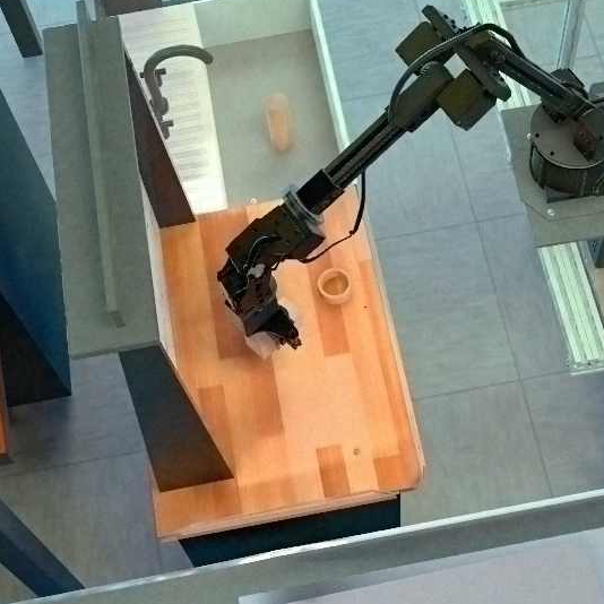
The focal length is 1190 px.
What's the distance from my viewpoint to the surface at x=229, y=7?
Close to 1.64 meters.

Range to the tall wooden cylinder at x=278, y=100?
That's 1.54 meters.

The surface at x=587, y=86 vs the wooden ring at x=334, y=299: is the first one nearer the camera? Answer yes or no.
No

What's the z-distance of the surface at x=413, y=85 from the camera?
Maybe 1.08 meters.

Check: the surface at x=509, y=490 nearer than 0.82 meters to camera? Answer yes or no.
No

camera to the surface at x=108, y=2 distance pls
1.60 meters or so.

